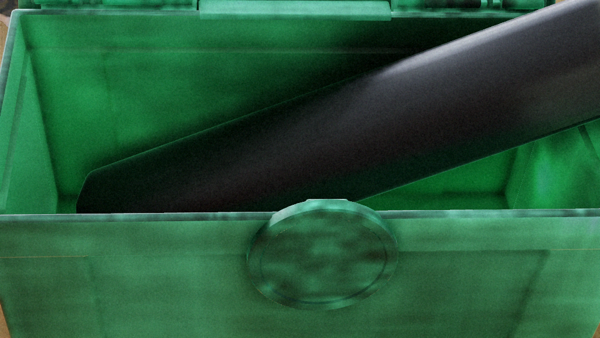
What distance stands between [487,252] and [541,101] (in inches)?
1.47

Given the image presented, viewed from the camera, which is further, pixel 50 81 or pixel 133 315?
pixel 50 81

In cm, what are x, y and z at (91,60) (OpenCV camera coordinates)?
(-5.2, -2.7, 27.8)

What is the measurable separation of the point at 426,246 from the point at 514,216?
1.9 centimetres

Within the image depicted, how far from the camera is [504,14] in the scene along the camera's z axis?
28.2 cm

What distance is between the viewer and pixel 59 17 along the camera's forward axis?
0.271 meters

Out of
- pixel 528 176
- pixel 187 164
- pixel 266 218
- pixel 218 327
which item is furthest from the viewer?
pixel 528 176

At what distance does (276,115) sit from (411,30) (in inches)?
1.61

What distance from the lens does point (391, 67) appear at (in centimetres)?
27.1

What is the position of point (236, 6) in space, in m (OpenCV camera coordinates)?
(-0.016, -0.040, 0.277)

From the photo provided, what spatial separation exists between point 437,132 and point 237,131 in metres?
0.052

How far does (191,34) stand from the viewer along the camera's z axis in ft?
0.909

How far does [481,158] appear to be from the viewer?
254mm

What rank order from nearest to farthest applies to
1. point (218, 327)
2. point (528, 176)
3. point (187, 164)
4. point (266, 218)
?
point (266, 218), point (218, 327), point (187, 164), point (528, 176)

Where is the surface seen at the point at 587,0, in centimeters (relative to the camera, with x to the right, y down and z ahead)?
(6.7, -3.9, 26.0)

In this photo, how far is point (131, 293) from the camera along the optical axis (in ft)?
0.770

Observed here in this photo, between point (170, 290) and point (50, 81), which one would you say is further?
point (50, 81)

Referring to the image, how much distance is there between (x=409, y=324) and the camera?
0.249m

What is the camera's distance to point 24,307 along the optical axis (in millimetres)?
233

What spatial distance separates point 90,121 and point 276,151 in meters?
0.056

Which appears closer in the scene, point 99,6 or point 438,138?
point 438,138

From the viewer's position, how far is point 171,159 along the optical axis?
27.7 cm

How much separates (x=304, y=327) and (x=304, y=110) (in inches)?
2.15
